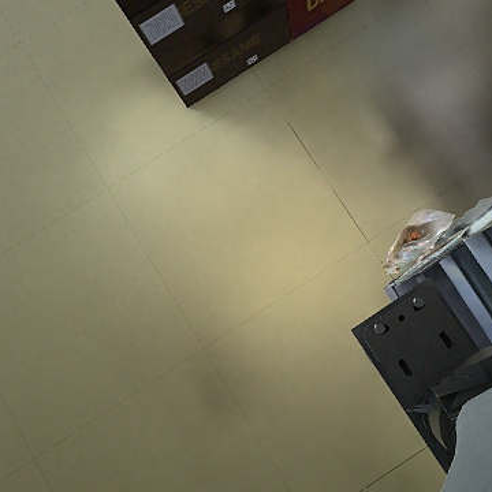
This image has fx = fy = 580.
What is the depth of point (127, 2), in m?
1.465
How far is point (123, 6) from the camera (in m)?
1.463
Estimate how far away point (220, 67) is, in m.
1.803
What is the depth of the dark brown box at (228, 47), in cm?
175.7
